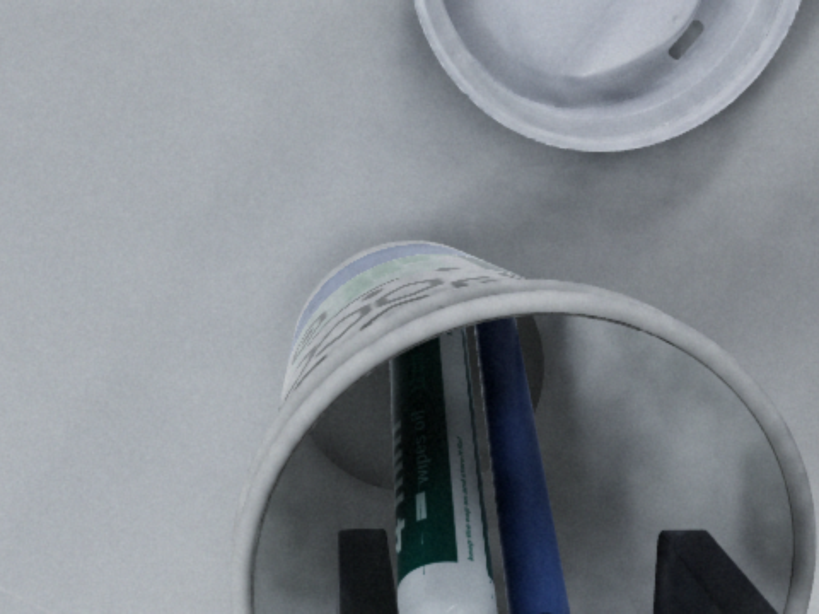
Question: Q: how far are the fingertips from the surface at (x=294, y=500) (millimetres)?
Answer: 69

Question: Give the along-axis distance from the fingertip plane to the surface at (x=98, y=359). [millimetres]
Answer: 117

Question: Tell me the up/down offset of the surface at (x=198, y=347) relative to the end effector's line of sight in the wrist image. [millimetres] Count up as positive.
Answer: +9

Question: Side of the surface at (x=198, y=347) with respect to the end effector: left or right?
Answer: left

Question: sideways + vertical offset from gripper axis to the surface at (x=98, y=359)
[millimetres] Positive means left and up.
Answer: [+84, +6]

